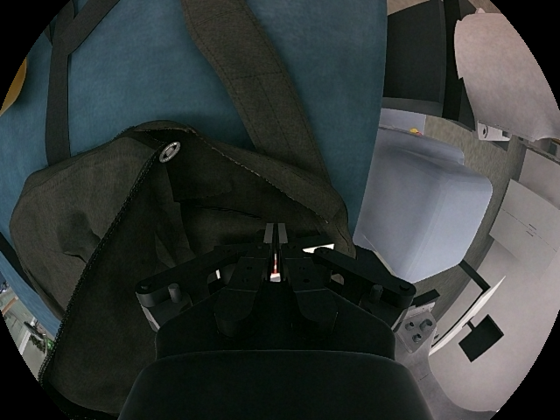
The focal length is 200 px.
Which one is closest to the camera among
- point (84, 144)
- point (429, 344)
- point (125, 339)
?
point (125, 339)

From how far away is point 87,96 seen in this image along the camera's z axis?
9.2 centimetres

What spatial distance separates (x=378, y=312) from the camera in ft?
0.231

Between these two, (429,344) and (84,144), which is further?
(429,344)

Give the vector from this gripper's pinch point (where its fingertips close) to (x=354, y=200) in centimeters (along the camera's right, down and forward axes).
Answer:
(7.4, -3.0, 3.1)

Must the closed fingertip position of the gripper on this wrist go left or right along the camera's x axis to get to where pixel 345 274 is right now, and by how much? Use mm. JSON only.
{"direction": "right", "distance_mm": 35}

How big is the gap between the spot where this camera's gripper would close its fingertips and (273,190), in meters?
0.037

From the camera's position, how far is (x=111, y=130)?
0.112m

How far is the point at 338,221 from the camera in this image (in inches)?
6.67

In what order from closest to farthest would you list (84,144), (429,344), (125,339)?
(125,339) → (84,144) → (429,344)

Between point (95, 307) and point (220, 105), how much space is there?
0.139 metres

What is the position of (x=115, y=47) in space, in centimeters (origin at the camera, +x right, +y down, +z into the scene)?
(-12.3, -12.1, 8.1)

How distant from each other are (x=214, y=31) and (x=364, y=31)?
11.5 centimetres

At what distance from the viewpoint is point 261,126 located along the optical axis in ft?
0.412

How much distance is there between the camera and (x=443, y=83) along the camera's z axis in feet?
0.459

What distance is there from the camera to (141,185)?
88 mm

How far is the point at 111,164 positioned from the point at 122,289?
0.234ft

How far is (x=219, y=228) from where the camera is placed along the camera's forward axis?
166mm

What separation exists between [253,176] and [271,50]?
93mm

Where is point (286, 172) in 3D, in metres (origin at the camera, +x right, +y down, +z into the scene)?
(0.004, -0.024, 0.128)

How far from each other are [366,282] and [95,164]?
0.170 metres

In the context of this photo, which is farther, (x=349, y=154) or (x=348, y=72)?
(x=349, y=154)

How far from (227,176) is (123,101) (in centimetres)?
10.3

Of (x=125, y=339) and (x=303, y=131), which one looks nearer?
(x=125, y=339)

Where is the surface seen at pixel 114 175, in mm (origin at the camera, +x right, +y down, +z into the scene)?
(-98, -20, 92)

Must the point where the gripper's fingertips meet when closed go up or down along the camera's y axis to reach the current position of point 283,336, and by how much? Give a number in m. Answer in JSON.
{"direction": "down", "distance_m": 0.018}

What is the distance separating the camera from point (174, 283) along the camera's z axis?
0.252 feet
